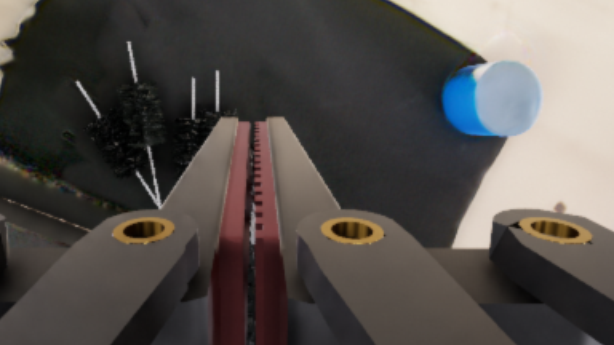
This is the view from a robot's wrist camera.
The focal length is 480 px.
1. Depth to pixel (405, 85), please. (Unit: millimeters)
Roughly 346 millimeters.
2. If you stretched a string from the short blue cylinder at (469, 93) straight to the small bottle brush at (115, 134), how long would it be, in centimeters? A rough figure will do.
Roughly 23 centimeters.
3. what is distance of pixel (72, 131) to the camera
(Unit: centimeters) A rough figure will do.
About 29 centimeters from the camera.
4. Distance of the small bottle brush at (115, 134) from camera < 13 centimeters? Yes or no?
No.
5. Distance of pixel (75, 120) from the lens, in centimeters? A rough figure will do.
Maybe 28 centimeters.
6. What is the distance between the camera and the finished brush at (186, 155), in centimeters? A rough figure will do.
Roughly 29 centimeters.
